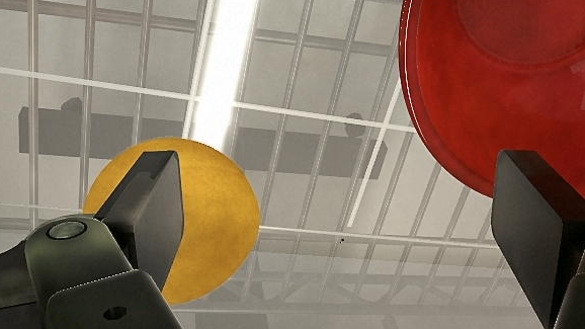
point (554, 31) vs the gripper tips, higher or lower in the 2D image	higher
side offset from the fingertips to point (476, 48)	6.2 cm to the right
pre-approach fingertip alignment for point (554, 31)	9.6 cm to the right; 1.4 cm up
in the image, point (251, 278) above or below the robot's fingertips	below
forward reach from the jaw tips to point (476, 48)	11.6 cm
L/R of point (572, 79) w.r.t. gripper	right
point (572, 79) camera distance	26.1 cm
